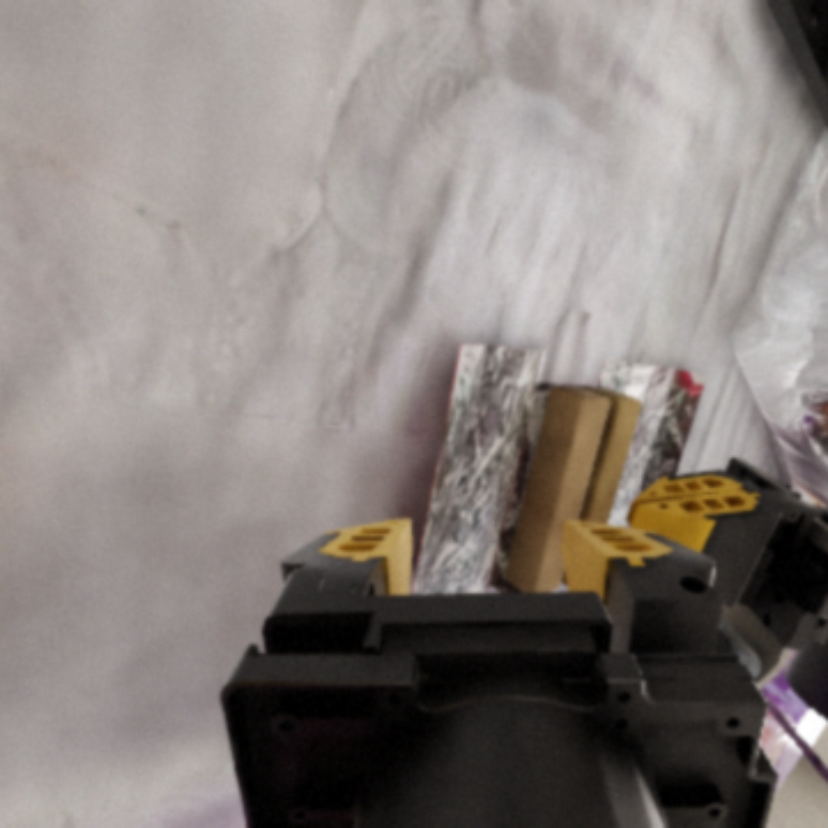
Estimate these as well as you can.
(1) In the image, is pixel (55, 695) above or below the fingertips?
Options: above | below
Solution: below
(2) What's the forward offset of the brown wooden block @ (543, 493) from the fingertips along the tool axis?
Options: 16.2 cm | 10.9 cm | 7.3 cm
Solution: 7.3 cm
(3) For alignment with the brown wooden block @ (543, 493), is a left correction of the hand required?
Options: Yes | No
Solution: No
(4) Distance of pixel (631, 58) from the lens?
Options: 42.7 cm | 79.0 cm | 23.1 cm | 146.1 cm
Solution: 23.1 cm
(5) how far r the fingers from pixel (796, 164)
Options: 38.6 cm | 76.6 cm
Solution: 38.6 cm
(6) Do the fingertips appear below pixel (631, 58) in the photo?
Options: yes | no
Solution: yes
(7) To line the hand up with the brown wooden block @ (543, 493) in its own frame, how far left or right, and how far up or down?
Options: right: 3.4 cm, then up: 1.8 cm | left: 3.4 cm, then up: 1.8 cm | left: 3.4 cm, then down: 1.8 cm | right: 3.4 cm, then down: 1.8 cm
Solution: right: 3.4 cm, then down: 1.8 cm
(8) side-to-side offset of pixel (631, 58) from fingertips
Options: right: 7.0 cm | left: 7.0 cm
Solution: right: 7.0 cm
